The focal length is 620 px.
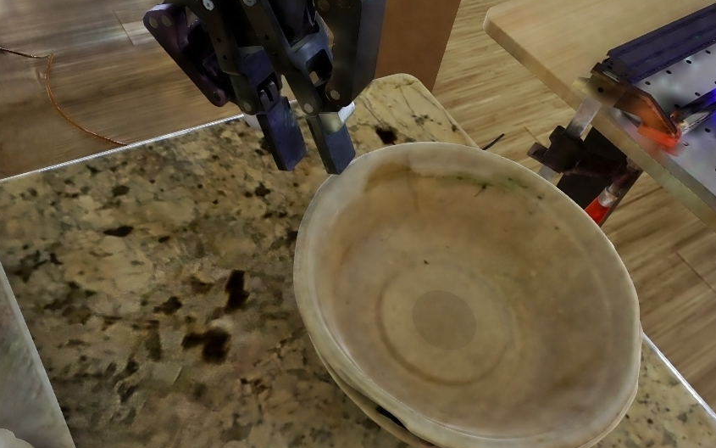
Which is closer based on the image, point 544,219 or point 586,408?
point 586,408

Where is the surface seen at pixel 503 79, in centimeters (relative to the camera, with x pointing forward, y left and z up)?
(208.6, -49.2, 48.7)

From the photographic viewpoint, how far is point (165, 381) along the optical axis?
1.184 feet

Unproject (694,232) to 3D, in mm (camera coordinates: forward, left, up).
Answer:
(1778, -979, -26)

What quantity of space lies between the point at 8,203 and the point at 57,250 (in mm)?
53

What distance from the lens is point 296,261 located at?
1.087 feet

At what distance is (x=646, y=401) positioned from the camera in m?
0.397

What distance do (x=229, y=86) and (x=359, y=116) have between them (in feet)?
0.652

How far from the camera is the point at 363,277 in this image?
1.313 ft

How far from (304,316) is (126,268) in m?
0.152

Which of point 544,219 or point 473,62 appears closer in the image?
point 544,219

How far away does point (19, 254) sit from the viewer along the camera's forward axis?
397mm

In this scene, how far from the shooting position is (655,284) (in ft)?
5.378

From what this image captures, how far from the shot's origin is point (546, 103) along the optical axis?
2043 mm

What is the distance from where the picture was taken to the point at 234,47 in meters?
0.305

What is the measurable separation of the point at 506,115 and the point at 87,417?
180.2 cm

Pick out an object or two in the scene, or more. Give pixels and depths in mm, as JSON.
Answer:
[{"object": "beige bowl", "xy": [476, 243], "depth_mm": 432}]

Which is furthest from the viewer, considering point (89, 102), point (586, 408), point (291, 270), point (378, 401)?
point (89, 102)
